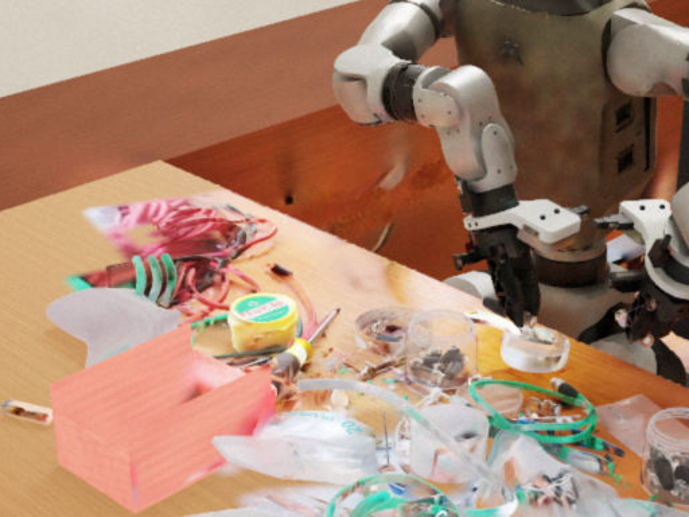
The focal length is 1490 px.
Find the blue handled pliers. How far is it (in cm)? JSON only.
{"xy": [599, 465], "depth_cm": 133.3}
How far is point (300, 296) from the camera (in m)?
1.676
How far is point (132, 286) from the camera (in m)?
1.668
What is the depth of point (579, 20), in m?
1.509
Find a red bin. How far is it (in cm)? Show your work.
Location: (131, 451)
Edge pixels: (59, 463), (270, 370)
Apparent span = √((270 - 59)² + (463 - 370)²) = 231 px
Actual span ≈ 21.3 cm
Depth = focal length × actual span / apparent span = 1490 × 21.3 / 231 = 137.4 cm
